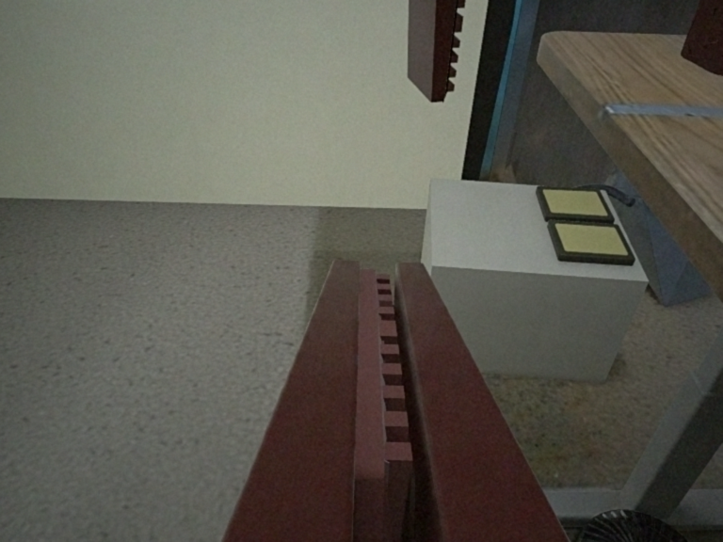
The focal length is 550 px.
<question>Does point (x=270, y=297) lie farther from the camera than the white rectangular box near (x=557, y=263)? Reply YES or NO.</question>
<answer>YES</answer>
<question>Does point (x=108, y=449) lie farther from the camera than point (x=680, y=481)? Reply YES or NO.</question>
<answer>YES</answer>
<question>Does point (x=165, y=413) lie farther from the camera than point (x=577, y=498)? Reply YES or NO.</question>
<answer>YES</answer>
<question>How far does point (x=236, y=393) lie from the point of view of this shot?</question>
<answer>1.29 m</answer>
<question>Measure the straight-line distance from the white rectangular box near (x=557, y=263) to point (x=577, y=498).</question>
<answer>0.47 m</answer>
<question>From where this photo was taken, how far away is point (x=25, y=356)?</question>
<answer>1.36 m</answer>
